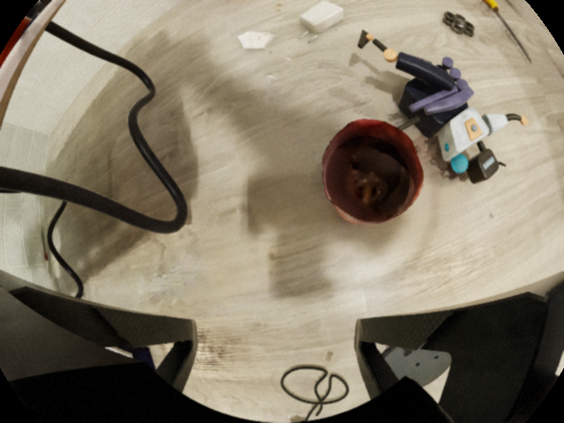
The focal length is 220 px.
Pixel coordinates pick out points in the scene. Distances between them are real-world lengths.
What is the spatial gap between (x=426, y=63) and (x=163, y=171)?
0.324 metres

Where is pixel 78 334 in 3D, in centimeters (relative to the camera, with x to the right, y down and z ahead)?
(-3.9, 2.4, 2.5)

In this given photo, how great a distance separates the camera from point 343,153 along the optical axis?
14.2 cm

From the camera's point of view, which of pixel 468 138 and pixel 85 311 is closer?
pixel 85 311

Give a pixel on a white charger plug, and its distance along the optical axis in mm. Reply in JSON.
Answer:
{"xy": [327, 12], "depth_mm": 230}

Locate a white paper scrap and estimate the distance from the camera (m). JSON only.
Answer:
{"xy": [263, 39], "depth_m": 0.274}

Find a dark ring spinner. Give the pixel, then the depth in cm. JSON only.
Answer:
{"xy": [444, 18], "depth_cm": 19.4}

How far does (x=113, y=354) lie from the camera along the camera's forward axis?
0.41 inches

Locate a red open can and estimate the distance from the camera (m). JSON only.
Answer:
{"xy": [389, 177], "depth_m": 0.134}

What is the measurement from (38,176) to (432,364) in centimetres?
43.3

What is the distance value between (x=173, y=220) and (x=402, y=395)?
0.267 m

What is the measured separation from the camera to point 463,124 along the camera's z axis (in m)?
0.153

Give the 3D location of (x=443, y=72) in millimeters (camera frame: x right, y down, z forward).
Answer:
(150, -129, 139)

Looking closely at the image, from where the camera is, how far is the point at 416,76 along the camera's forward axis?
15.3cm

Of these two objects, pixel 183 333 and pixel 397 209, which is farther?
pixel 397 209

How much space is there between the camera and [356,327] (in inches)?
3.22

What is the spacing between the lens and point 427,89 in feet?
0.573

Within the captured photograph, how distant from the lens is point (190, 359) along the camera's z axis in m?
0.068

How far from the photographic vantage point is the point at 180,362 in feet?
0.204

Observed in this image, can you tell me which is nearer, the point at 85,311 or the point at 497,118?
the point at 85,311

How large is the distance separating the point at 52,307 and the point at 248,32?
1.348 ft
